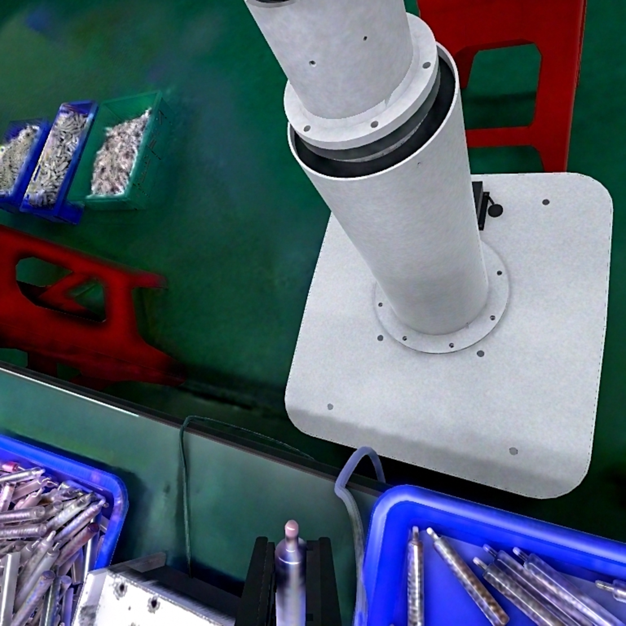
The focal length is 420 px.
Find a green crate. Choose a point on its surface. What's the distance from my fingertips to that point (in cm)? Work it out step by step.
Where the fingertips would meet: pixel (293, 559), depth ≈ 13.3 cm
Green crate: pixel (126, 202), depth ≈ 171.0 cm
Forward = object depth - fingertip depth = 171.0 - 13.3 = 157.7 cm
Right of the fingertips ≈ -75.2 cm
Down from the fingertips ≈ -52.8 cm
Distance = √(forward² + right² + down²) = √(157.7² + (-75.2)² + (-52.8)²) = 182.5 cm
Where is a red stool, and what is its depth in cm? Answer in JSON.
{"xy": [39, 317], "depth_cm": 103.4}
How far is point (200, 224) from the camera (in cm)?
159.2
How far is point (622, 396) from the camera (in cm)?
91.6
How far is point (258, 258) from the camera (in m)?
1.430
